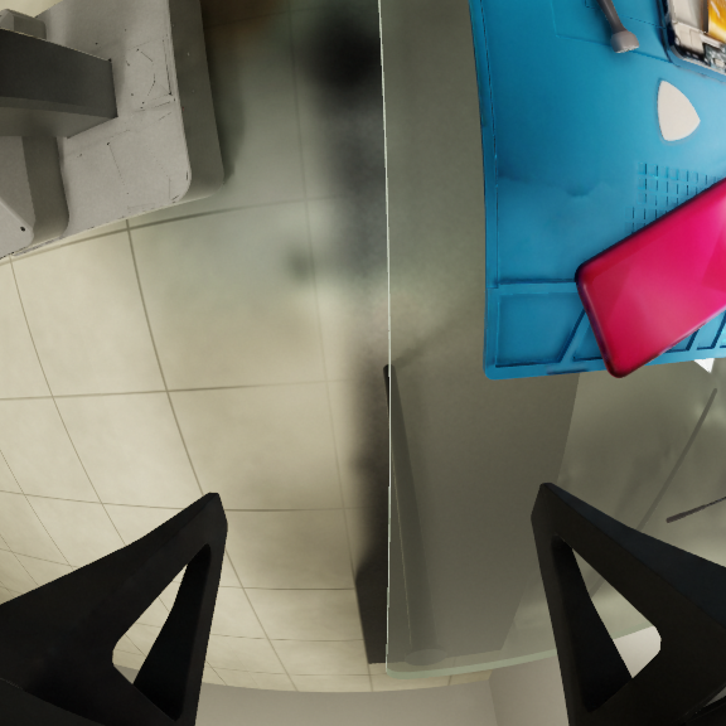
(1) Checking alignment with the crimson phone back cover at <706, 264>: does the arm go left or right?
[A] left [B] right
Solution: B
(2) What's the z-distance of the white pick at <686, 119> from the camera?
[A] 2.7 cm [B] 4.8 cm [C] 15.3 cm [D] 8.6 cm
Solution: C
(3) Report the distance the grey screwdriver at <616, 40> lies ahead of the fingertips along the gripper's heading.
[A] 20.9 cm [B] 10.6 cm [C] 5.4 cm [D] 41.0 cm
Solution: B
